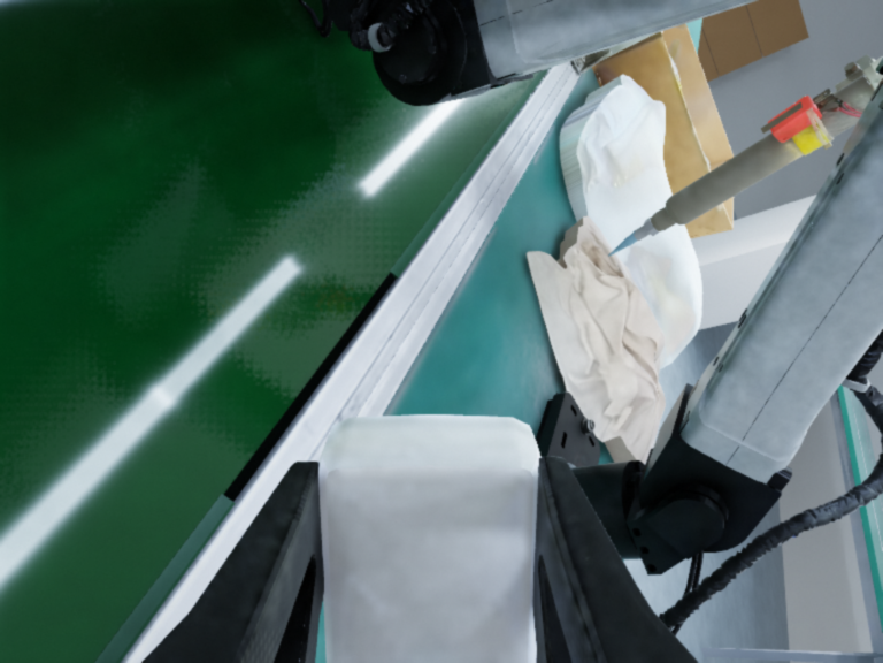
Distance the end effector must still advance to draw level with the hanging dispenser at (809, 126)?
34.0 cm
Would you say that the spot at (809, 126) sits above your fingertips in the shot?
yes
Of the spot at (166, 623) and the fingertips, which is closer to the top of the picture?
the fingertips
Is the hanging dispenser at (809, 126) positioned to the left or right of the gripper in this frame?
right
